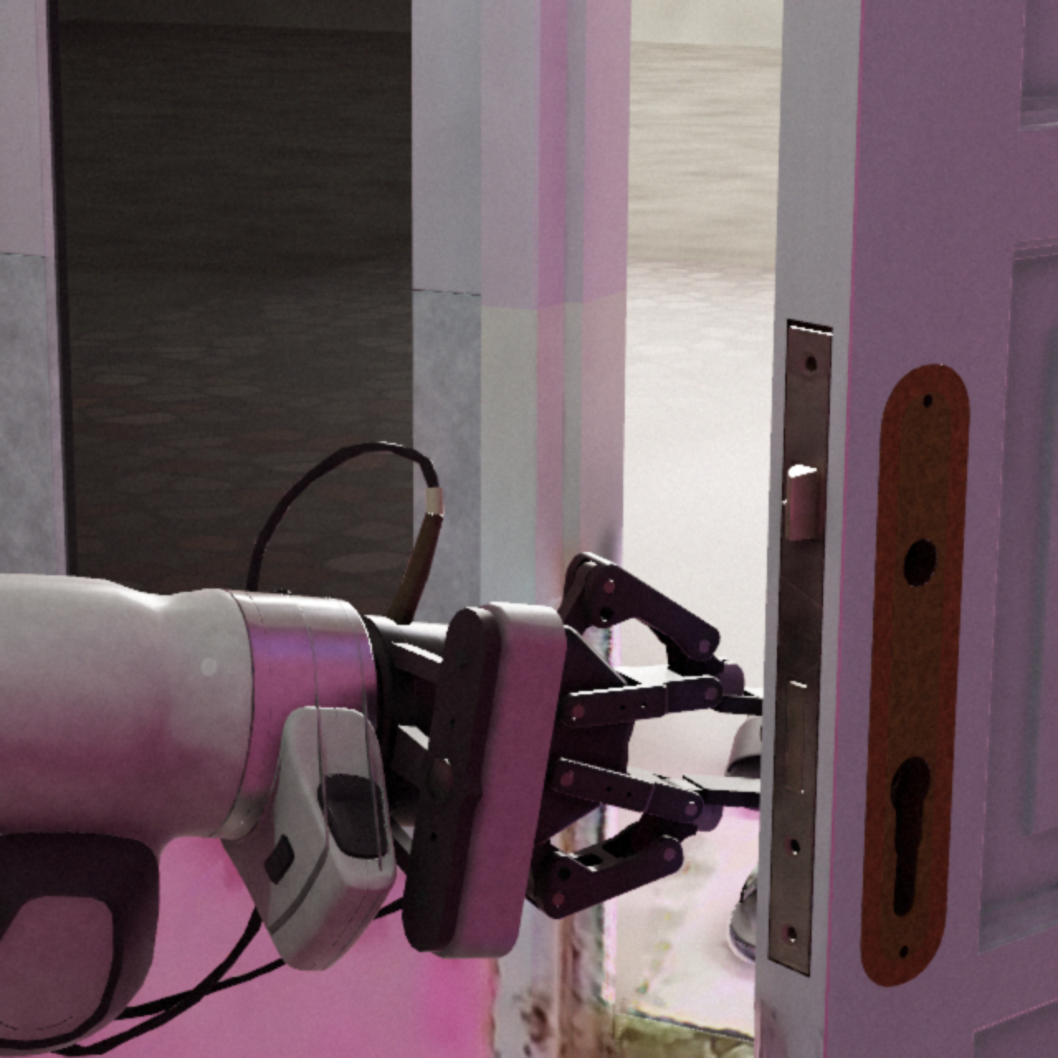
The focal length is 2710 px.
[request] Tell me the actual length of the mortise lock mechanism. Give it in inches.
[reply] 9.3
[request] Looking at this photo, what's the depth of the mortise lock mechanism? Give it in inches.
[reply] 37.3
